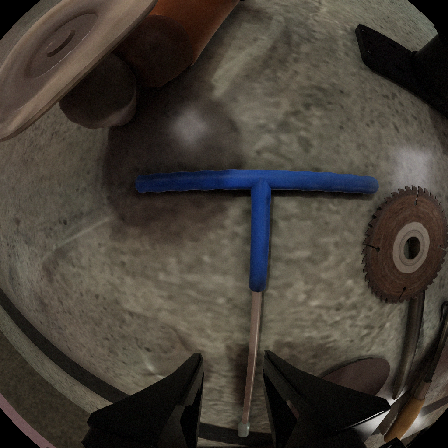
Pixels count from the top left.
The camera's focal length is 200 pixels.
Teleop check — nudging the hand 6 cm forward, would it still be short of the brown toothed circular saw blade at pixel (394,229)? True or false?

false

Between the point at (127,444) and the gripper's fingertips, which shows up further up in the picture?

the gripper's fingertips

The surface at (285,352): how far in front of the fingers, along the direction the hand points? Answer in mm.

42 mm

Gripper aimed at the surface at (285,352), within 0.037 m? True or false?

false

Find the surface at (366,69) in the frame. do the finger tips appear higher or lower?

lower

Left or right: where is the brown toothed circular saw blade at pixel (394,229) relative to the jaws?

right

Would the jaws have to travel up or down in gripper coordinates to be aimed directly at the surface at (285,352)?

down

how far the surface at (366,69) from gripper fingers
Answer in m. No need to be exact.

0.27 m

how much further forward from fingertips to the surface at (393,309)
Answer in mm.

31 mm

